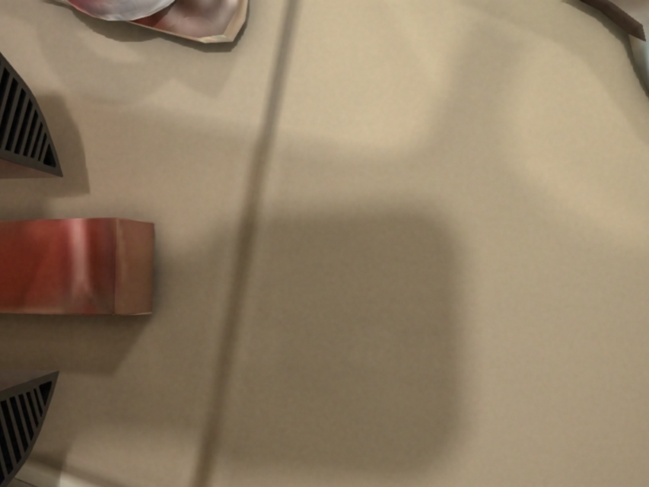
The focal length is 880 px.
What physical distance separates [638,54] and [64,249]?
0.389ft

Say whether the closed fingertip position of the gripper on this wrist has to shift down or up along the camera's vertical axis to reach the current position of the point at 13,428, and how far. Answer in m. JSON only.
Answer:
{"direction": "down", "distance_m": 0.027}

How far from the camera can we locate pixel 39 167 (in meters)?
0.169

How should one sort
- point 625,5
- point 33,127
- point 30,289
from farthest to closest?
point 30,289 → point 33,127 → point 625,5

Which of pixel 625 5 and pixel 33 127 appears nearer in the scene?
pixel 625 5

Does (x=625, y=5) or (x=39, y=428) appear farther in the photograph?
(x=39, y=428)

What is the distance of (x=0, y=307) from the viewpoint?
0.629 feet

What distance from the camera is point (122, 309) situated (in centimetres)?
18.2

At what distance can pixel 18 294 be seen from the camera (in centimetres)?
19.0

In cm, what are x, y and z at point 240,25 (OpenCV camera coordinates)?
(-1.7, -4.5, 18.1)

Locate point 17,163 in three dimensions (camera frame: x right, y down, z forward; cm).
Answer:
(-5.5, -1.4, 16.1)

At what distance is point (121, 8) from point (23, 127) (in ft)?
0.109

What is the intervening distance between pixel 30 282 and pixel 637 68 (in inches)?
5.05

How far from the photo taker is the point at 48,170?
172 millimetres

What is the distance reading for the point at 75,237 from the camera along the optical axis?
0.184 m

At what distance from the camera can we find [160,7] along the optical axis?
0.178 metres

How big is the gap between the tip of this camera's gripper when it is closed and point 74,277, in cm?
1.4

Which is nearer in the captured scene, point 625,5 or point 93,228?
point 625,5

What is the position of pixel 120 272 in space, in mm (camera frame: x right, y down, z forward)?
(-42, 6, 181)

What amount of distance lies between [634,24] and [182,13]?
8.8 centimetres

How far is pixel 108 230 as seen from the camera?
18.0 centimetres

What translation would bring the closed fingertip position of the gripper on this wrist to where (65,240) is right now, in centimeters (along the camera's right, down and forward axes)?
(1.2, -0.7, 0.3)

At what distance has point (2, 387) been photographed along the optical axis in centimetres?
15.9

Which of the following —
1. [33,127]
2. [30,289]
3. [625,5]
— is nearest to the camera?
[625,5]

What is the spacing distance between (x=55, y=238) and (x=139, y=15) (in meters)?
0.049
